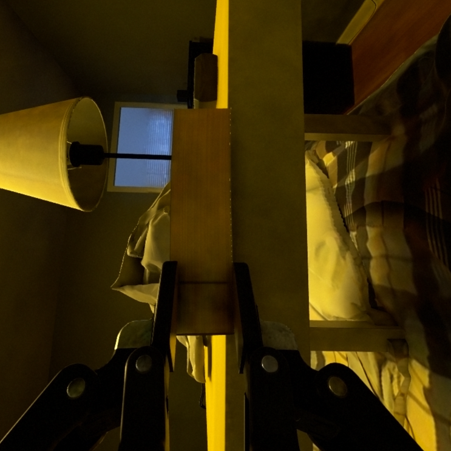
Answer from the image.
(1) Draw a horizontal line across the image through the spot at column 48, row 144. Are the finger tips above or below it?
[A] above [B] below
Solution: B
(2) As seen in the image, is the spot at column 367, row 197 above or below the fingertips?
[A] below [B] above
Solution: B
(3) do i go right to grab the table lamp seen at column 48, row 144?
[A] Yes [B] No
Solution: B
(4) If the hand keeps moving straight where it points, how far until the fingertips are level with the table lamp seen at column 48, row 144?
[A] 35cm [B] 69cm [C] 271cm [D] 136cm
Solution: A
